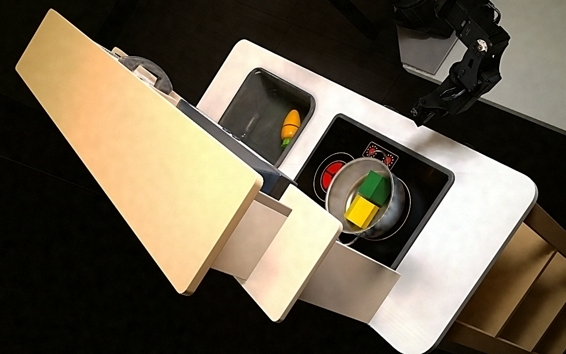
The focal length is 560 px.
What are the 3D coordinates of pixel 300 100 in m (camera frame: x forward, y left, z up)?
(1.172, -0.037, 0.159)

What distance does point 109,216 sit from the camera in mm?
2472

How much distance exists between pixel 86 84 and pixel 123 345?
127.7 cm

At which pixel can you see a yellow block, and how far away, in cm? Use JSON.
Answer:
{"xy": [367, 212], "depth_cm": 85.7}

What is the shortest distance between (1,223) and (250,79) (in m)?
1.213

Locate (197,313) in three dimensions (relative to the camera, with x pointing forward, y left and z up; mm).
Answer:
(1887, 287, -457)

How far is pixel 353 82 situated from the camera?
1.806m

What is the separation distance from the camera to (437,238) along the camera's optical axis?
31.61 inches

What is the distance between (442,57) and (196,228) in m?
0.713

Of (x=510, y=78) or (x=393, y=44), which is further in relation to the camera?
(x=393, y=44)

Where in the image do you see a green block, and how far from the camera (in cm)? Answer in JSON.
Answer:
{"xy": [375, 186], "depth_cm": 85.1}

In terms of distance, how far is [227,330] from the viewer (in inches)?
69.68

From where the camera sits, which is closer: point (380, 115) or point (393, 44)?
point (380, 115)

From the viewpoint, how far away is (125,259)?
89.66 inches

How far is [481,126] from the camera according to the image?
1.453 metres

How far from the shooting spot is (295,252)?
0.609 metres

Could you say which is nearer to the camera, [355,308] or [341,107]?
[355,308]

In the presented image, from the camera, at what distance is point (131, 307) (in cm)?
213.8

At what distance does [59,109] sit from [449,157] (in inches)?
22.76
